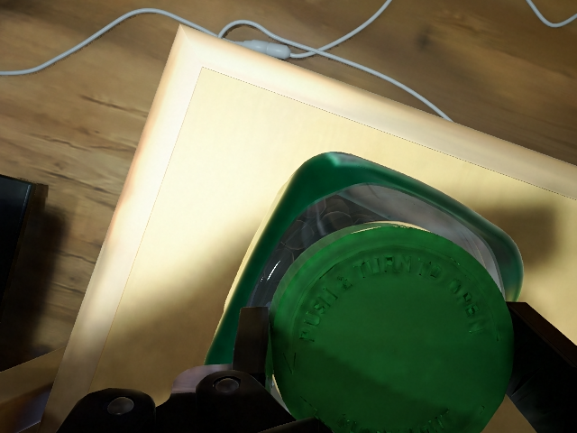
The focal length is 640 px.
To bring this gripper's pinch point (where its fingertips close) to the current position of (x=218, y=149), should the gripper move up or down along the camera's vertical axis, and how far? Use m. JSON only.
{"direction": "up", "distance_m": 0.076}

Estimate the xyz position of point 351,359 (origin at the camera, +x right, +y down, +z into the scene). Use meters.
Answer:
(0.015, 0.033, 0.150)

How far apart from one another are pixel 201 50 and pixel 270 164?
90 mm

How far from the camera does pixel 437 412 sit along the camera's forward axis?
0.493 ft

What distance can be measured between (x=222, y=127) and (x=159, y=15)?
85.6 cm

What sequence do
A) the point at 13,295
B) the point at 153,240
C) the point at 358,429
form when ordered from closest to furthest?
1. the point at 358,429
2. the point at 153,240
3. the point at 13,295

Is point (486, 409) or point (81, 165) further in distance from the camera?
point (81, 165)

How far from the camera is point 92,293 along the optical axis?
43.1cm

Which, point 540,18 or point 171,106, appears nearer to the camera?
point 171,106

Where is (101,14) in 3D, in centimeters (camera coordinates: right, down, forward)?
(-35.0, -37.7, 119.9)

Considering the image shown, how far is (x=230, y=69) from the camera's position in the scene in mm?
434

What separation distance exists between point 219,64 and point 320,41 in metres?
0.824

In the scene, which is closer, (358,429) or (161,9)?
(358,429)

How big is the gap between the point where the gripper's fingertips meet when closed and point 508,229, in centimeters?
30.2

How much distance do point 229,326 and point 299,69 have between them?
11.42 inches

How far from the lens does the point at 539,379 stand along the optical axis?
140 mm

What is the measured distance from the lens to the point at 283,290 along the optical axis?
15.3 centimetres

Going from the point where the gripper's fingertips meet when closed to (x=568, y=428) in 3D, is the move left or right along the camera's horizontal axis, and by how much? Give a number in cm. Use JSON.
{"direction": "right", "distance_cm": 3.4}

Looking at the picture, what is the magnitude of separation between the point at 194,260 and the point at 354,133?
13.9 cm

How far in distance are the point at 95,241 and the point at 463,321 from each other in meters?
1.122

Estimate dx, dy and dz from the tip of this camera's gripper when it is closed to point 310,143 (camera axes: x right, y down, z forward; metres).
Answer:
(-0.009, -0.080, 0.266)

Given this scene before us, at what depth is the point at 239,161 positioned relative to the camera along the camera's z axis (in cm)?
43.4

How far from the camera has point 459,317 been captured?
5.92 inches

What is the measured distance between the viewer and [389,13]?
1.225 m

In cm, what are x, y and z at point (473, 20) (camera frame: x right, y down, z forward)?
(35.7, -37.8, 123.3)

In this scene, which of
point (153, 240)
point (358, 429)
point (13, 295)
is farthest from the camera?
point (13, 295)

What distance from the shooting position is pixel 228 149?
1.424ft
